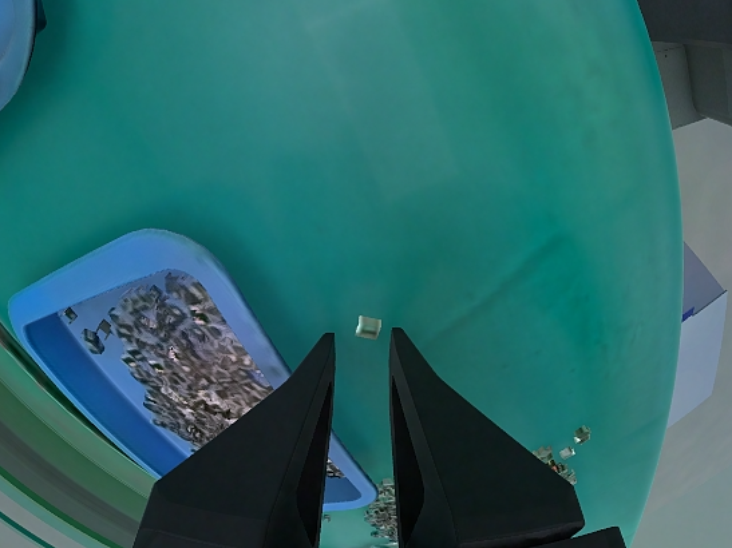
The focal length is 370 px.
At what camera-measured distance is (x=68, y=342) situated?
0.407ft

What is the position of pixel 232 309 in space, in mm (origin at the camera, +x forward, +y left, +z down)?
(92, 34, 9)

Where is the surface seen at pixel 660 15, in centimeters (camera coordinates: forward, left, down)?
(31.2, -40.7, -35.5)

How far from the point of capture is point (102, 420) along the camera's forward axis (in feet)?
0.440

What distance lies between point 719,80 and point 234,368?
77.3cm

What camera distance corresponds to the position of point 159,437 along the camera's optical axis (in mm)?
159

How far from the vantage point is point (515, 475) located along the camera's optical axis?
0.046 m

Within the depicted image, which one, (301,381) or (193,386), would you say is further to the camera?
(193,386)

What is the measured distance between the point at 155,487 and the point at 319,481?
0.056 metres

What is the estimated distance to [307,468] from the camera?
0.092 meters

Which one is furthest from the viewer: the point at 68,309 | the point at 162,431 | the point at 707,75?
the point at 707,75

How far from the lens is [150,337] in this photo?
11.7 cm

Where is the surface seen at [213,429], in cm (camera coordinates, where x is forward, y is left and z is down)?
(14.3, 6.6, 6.7)

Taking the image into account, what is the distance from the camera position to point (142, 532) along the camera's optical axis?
0.037m

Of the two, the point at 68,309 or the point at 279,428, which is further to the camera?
the point at 68,309

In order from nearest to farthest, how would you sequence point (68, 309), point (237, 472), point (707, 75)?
point (237, 472), point (68, 309), point (707, 75)

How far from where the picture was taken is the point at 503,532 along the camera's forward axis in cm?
3.7

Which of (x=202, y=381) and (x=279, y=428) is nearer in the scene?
(x=279, y=428)

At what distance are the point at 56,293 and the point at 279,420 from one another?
9.0 centimetres

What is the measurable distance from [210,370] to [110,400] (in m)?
0.069

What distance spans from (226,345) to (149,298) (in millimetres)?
30

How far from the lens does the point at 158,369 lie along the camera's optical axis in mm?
125

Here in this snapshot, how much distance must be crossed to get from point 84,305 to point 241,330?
78 millimetres
